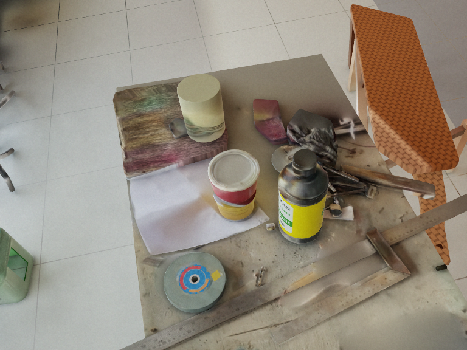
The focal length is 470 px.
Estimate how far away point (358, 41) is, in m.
1.818
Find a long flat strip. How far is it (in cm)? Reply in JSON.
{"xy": [280, 328], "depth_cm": 89.1}
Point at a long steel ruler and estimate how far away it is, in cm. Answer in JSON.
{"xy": [189, 324], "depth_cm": 91.0}
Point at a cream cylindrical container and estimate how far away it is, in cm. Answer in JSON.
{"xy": [197, 120], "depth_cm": 109.4}
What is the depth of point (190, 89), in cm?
108.0
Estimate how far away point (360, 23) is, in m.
1.887
